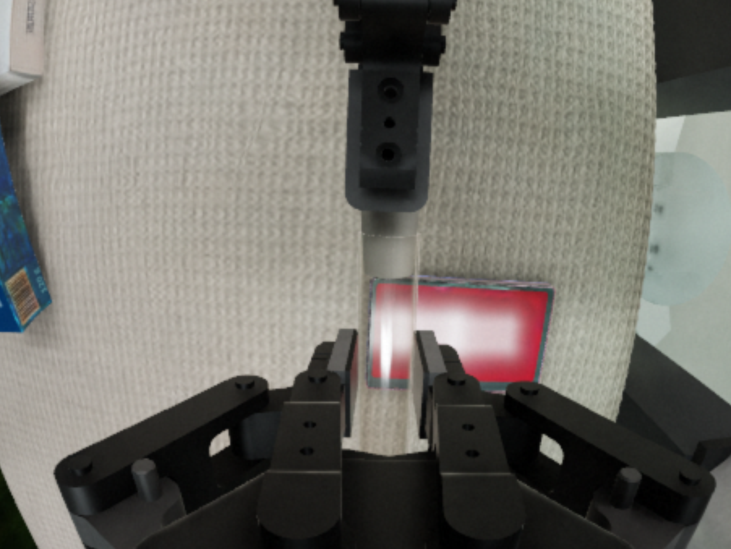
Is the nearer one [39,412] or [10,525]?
[39,412]

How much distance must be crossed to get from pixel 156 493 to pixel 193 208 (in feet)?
0.809

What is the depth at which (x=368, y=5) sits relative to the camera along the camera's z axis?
0.278 ft

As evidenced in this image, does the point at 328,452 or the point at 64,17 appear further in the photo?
the point at 64,17

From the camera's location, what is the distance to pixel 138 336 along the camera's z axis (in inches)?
12.49

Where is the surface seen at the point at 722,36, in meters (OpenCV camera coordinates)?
(0.327, -0.221, 0.290)

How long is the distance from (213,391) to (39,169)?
306mm

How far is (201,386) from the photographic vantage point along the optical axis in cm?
32.5

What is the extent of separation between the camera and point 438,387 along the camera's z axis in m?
0.112

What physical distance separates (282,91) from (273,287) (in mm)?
129

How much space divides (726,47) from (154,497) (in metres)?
0.492

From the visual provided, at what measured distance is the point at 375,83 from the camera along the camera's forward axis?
0.343 feet

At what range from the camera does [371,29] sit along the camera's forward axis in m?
0.093

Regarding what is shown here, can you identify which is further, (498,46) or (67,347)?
(67,347)

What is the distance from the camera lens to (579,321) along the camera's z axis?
30.3 cm

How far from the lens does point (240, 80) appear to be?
0.893 feet

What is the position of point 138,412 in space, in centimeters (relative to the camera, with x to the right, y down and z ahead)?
(-18.7, 11.3, 33.4)
